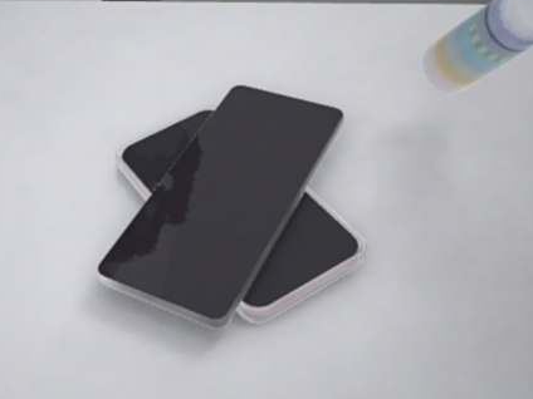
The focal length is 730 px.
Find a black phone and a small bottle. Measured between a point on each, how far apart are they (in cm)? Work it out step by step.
Black phone: pixel (243, 148), depth ≈ 42.4 cm
Small bottle: pixel (503, 37), depth ≈ 36.0 cm
Gap across the image ≈ 13.2 cm
Depth gap = 42.4 - 36.0 = 6.4 cm
Distance = √(gap across the image² + depth gap²) = √(13.2² + 6.4²) = 14.7 cm
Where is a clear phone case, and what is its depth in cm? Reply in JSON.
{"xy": [304, 294], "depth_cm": 36.4}
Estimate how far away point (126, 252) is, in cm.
38.0
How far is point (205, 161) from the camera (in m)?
0.420
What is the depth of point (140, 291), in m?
0.362
